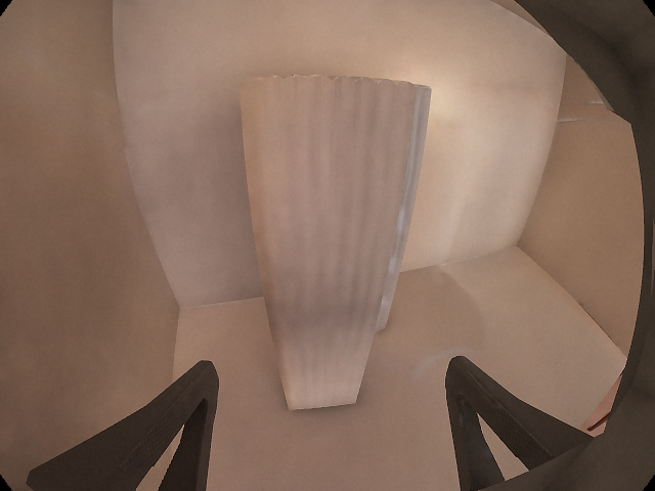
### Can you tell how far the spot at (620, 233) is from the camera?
It's roughly 7.9 inches from the lens.

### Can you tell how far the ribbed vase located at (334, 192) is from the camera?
It's roughly 3.6 inches from the lens.

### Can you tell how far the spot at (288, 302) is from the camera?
It's roughly 4.6 inches from the lens.

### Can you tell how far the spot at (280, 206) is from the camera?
It's roughly 3.6 inches from the lens.

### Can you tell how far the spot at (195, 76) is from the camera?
It's roughly 6.2 inches from the lens.

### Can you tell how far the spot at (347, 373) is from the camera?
It's roughly 6.4 inches from the lens.

